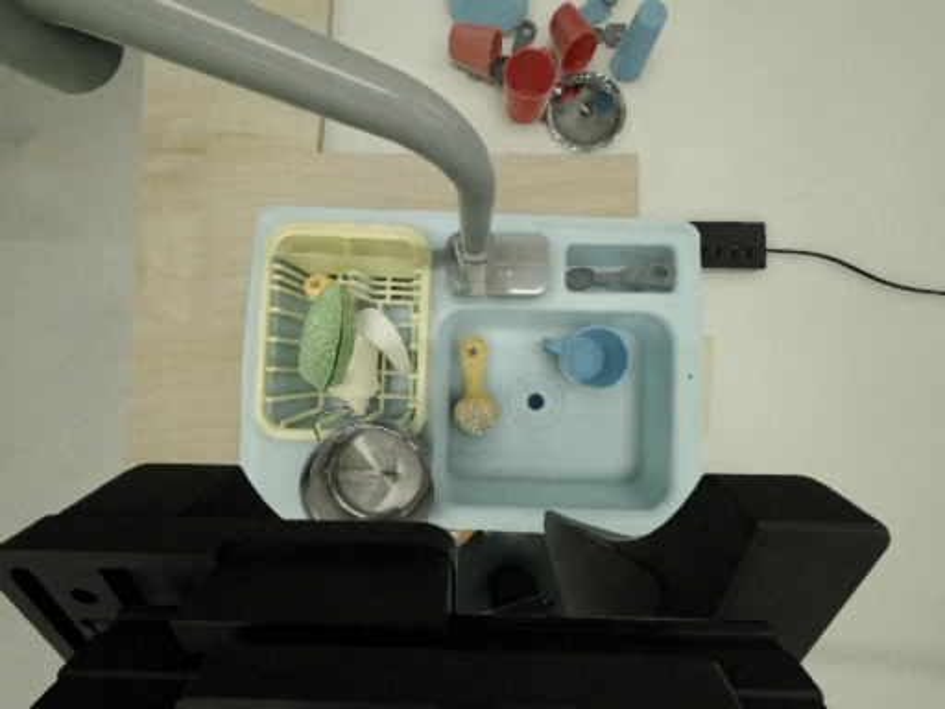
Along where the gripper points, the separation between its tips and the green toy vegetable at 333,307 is 0.122m.
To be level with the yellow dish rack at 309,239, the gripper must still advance 0.158m.
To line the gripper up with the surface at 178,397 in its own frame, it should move 0.346m left and 0.035m down.
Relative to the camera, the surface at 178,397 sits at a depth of 0.332m.
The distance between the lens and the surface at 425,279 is 0.239m.
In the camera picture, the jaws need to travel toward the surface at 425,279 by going up.
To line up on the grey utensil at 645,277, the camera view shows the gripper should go up.
